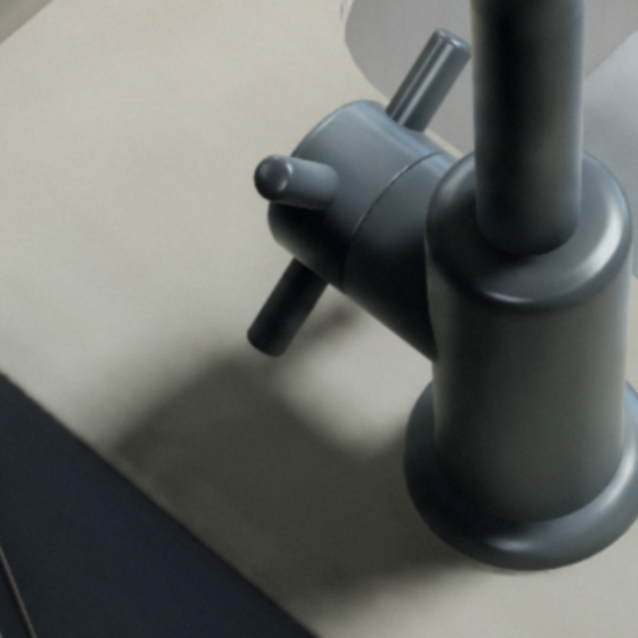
[request] Camera-to-grey tap handle near 383,150 range? (Unit: m)
[reply] 0.462 m
[request] Camera-to-spot at pixel 241,318 range? (Unit: m)
[reply] 0.524 m
[request] Camera-to-spot at pixel 596,342 range? (Unit: m)
[reply] 0.440 m
[request] Camera-to-spot at pixel 280,425 range? (Unit: m)
[reply] 0.511 m
[request] Camera-to-spot at pixel 122,138 range? (Unit: m)
[reply] 0.549 m
[request] Camera-to-spot at pixel 202,336 range? (Unit: m)
[reply] 0.523 m
[request] How distant is the grey tap handle near 383,150 from the spot at pixel 449,493? (Unit: m)
[reply] 0.071 m
[request] Could you work out the distance between the spot at pixel 103,6 and the spot at pixel 122,138? (Unit: m)
[reply] 0.035 m
